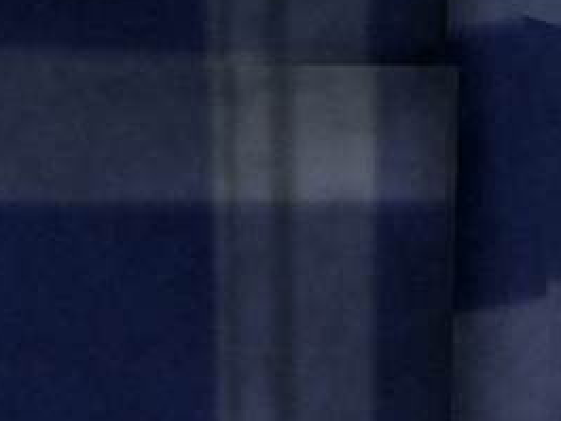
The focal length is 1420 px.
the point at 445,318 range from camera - 12 cm
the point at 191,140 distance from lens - 12 cm
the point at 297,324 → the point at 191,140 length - 2 cm
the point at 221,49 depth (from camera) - 12 cm
